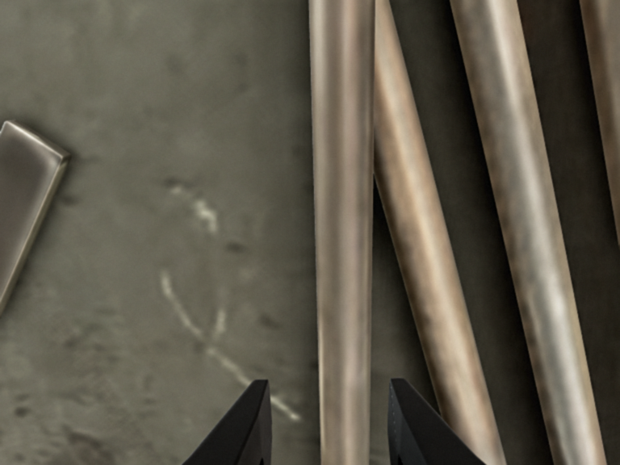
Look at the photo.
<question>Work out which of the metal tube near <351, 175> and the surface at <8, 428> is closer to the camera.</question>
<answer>metal tube near <351, 175></answer>
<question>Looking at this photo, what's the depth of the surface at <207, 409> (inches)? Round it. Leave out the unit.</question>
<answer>7</answer>
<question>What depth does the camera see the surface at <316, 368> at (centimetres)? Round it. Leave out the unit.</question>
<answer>16</answer>
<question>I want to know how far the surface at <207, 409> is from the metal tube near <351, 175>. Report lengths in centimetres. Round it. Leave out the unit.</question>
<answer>10</answer>
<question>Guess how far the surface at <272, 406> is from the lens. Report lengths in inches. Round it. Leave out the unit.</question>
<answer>7</answer>
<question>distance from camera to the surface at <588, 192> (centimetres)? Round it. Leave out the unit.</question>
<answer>14</answer>
